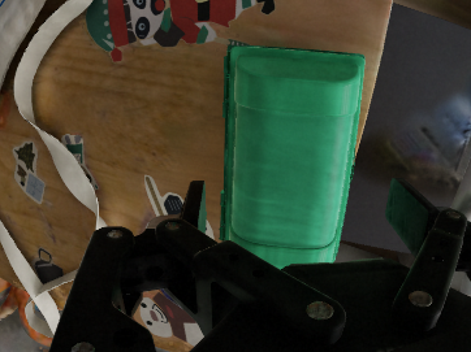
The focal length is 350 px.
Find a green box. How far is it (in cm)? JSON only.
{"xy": [279, 142], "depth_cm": 17.3}
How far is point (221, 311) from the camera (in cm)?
9.2
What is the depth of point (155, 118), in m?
0.289
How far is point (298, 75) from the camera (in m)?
0.165
